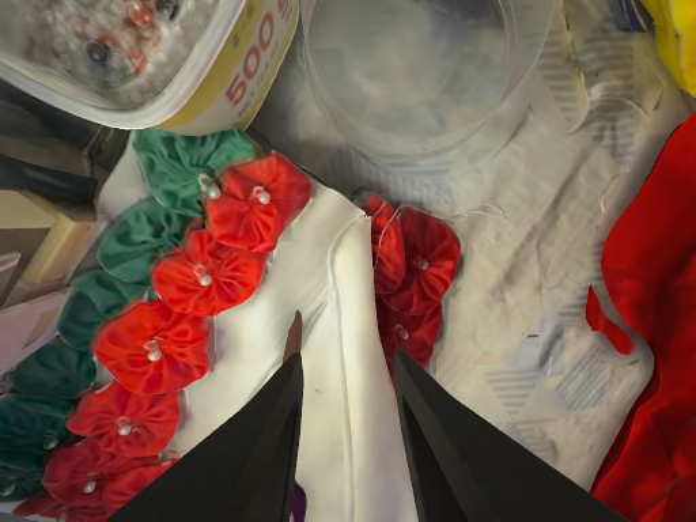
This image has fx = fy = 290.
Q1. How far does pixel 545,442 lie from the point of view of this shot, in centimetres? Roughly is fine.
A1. 23 centimetres.

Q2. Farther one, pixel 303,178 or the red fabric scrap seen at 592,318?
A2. The red fabric scrap seen at 592,318.

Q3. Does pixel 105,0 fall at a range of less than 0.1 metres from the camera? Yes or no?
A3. No.

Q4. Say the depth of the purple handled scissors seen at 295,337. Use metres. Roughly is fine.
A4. 0.18 metres.

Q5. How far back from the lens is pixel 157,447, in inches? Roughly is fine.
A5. 7 inches.

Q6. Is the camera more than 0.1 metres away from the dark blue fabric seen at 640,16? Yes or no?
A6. Yes.

